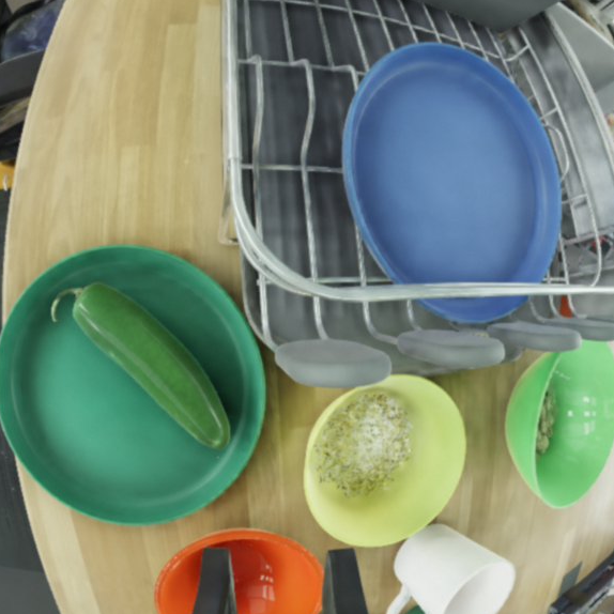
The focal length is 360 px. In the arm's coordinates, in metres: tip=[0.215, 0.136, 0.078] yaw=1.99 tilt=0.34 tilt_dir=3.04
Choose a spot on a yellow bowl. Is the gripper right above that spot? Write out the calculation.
Yellow bowl: at (350, 517)
Going straight down, the gripper lands at: (233, 436)
Gap right in the picture ≈ 0.080 m
Gap up in the picture ≈ -0.063 m
Picture right, in the arm's axes = (cos(yaw), sin(yaw)) = (cos(1.99), sin(1.99)) = (-0.407, 0.913)
Picture up, in the arm's axes = (-sin(yaw), cos(yaw)) = (-0.913, -0.407)
Move = gap right × picture right + gap up × picture up = 0.080 × (-0.407, 0.913) + (-0.063) × (-0.913, -0.407) = (0.025, 0.099) m
New position = tip + move = (0.215, 0.136) + (0.025, 0.099) = (0.240, 0.235) m
Distance to move = √(0.025² + 0.099²) = 0.102 m
Lined up (within 0.02 m)? 0.102 ≥ 0.02, so no
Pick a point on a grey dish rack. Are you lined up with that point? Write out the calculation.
Grey dish rack: at (585, 135)
Going straight down, the gripper lands at: (233, 436)
Gap right in the picture ≈ 0.299 m
Gap up in the picture ≈ 0.243 m
Picture right, in the arm's axes = (cos(yaw), sin(yaw)) = (cos(1.99), sin(1.99)) = (-0.407, 0.913)
Picture up, in the arm's axes = (-sin(yaw), cos(yaw)) = (-0.913, -0.407)
Move = gap right × picture right + gap up × picture up = 0.299 × (-0.407, 0.913) + 0.243 × (-0.913, -0.407) = (-0.344, 0.174) m
New position = tip + move = (0.215, 0.136) + (-0.344, 0.174) = (-0.129, 0.310) m
Distance to move = √((-0.344)² + 0.174²) = 0.386 m
Lined up (within 0.02 m)? 0.386 ≥ 0.02, so no
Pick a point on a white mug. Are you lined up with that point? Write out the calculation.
White mug: at (472, 581)
Going straight down, the gripper lands at: (233, 436)
Gap right in the picture ≈ 0.195 m
Gap up in the picture ≈ -0.147 m
Picture right, in the arm's axes = (cos(yaw), sin(yaw)) = (cos(1.99), sin(1.99)) = (-0.407, 0.913)
Picture up, in the arm's axes = (-sin(yaw), cos(yaw)) = (-0.913, -0.407)
Move = gap right × picture right + gap up × picture up = 0.195 × (-0.407, 0.913) + (-0.147) × (-0.913, -0.407) = (0.055, 0.238) m
New position = tip + move = (0.215, 0.136) + (0.055, 0.238) = (0.270, 0.374) m
Distance to move = √(0.055² + 0.238²) = 0.244 m
Lined up (within 0.02 m)? 0.244 ≥ 0.02, so no
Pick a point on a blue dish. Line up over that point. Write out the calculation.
Blue dish: at (425, 144)
Going straight down, the gripper lands at: (233, 436)
Gap right in the picture ≈ 0.111 m
Gap up in the picture ≈ 0.185 m
Picture right, in the arm's axes = (cos(yaw), sin(yaw)) = (cos(1.99), sin(1.99)) = (-0.407, 0.913)
Picture up, in the arm's axes = (-sin(yaw), cos(yaw)) = (-0.913, -0.407)
Move = gap right × picture right + gap up × picture up = 0.111 × (-0.407, 0.913) + 0.185 × (-0.913, -0.407) = (-0.214, 0.026) m
New position = tip + move = (0.215, 0.136) + (-0.214, 0.026) = (0.001, 0.162) m
Distance to move = √((-0.214)² + 0.026²) = 0.216 m
Lined up before moving (within 0.02 m)? 0.216 ≥ 0.02, so no
